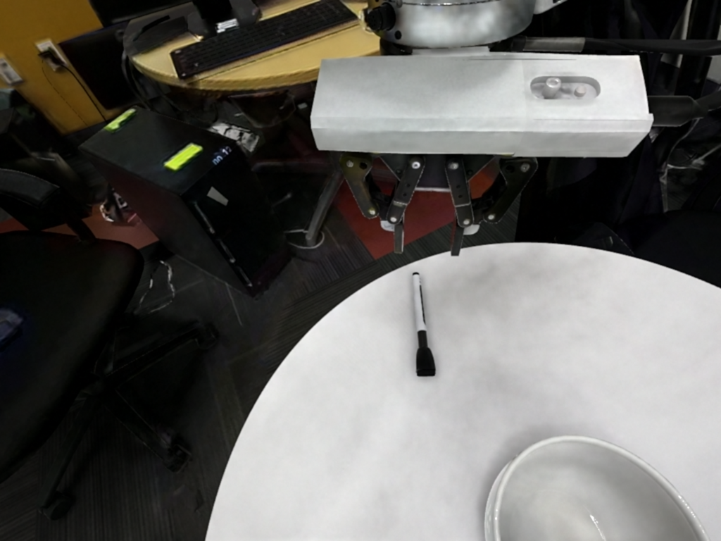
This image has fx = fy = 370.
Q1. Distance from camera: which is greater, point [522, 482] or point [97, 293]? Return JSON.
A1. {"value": "point [97, 293]"}

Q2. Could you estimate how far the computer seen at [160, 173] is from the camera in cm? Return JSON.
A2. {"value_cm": 100.0}

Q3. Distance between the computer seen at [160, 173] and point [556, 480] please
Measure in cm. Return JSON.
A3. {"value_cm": 107.5}

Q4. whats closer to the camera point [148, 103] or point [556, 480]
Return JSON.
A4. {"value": "point [556, 480]"}

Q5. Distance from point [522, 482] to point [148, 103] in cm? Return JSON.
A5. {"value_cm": 139.0}

